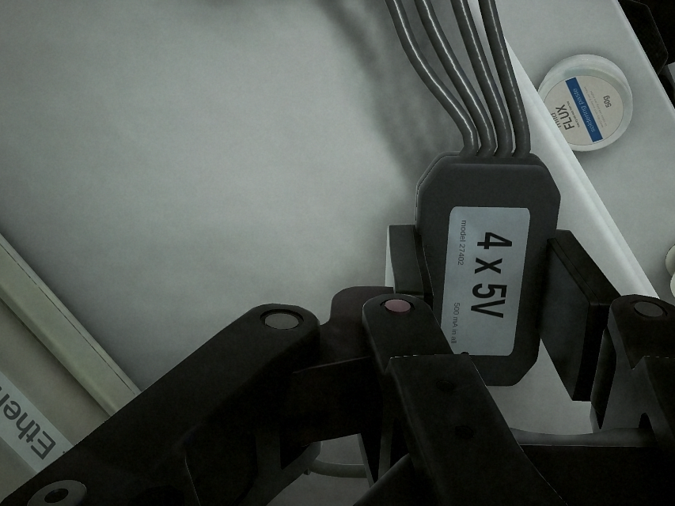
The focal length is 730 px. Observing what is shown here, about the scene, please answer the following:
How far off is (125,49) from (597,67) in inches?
13.04

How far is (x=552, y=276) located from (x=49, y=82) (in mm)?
147

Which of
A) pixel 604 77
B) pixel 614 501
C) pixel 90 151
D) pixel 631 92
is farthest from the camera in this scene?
pixel 631 92

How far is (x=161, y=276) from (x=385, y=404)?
14.6cm

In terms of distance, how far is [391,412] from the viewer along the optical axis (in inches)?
3.86

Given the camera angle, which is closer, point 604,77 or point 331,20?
point 331,20

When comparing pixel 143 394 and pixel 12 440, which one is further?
pixel 12 440

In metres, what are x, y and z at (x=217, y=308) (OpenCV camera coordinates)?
(-0.038, 0.018, 0.234)

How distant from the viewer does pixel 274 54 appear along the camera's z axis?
0.596 ft

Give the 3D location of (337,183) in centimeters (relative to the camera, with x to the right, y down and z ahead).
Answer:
(0.0, -1.9, 19.6)

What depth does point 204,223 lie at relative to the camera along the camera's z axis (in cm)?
21.7

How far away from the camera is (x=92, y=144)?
0.699 feet

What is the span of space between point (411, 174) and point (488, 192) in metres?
0.042

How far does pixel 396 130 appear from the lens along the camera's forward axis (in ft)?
0.601

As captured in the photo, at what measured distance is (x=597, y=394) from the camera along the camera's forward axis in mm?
126

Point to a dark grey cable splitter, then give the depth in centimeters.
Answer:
(481, 246), 15.4 centimeters

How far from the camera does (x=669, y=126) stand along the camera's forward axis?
18.57 inches

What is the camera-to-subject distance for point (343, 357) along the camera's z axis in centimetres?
11.5
